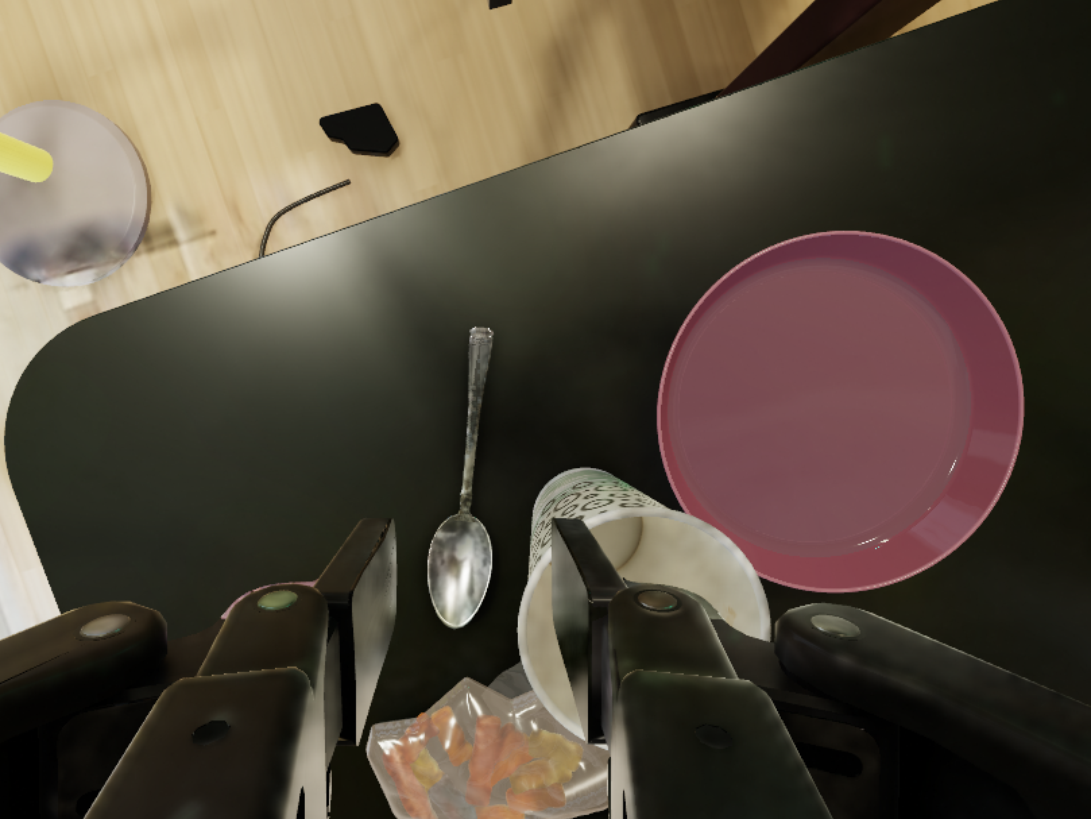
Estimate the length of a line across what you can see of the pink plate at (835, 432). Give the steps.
True size ≈ 18.6 cm
Edge pixels: (707, 291), (978, 527)
Apparent size = sqrt((978 - 707)^2 + (527 - 291)^2) = 359 px
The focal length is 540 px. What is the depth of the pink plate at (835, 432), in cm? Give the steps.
Depth = focal length * true size / apparent size = 540 * 18.6 / 359 = 28.0 cm
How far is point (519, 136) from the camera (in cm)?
101.1
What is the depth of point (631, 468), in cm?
30.3
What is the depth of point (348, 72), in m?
1.009
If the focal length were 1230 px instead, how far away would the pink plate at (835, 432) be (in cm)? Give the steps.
Depth = focal length * true size / apparent size = 1230 * 18.6 / 359 = 63.7 cm
